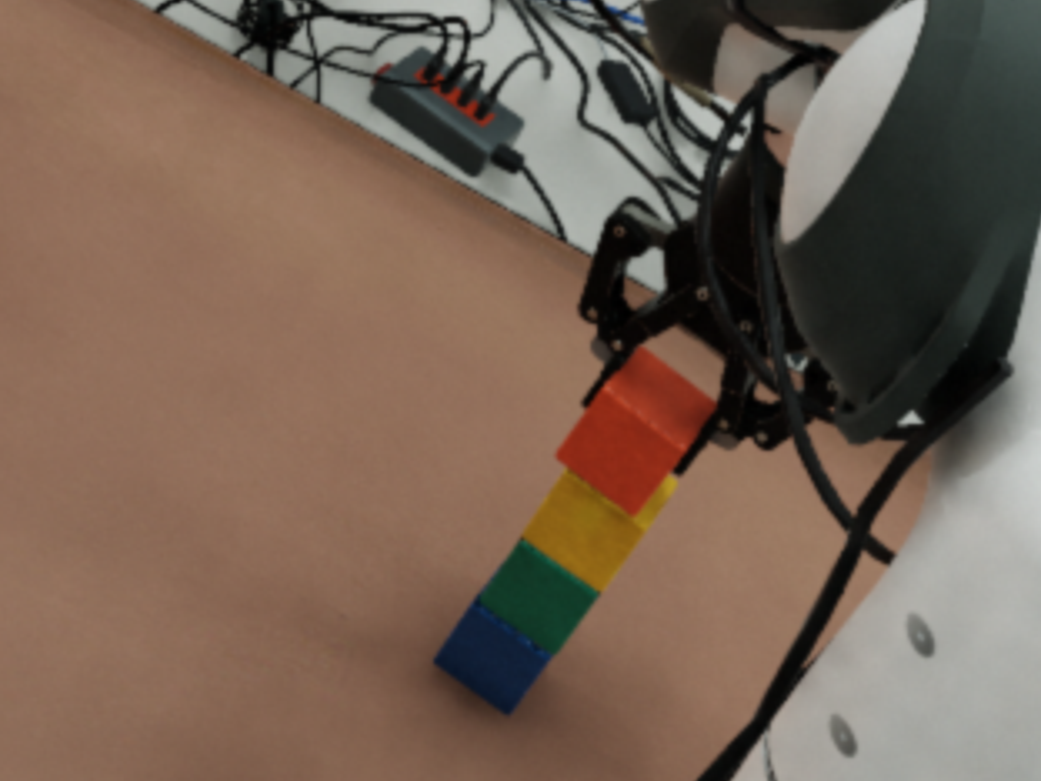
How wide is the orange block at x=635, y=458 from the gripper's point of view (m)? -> About 0.05 m
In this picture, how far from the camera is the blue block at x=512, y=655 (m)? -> About 1.33 m
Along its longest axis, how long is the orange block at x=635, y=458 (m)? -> About 0.07 m
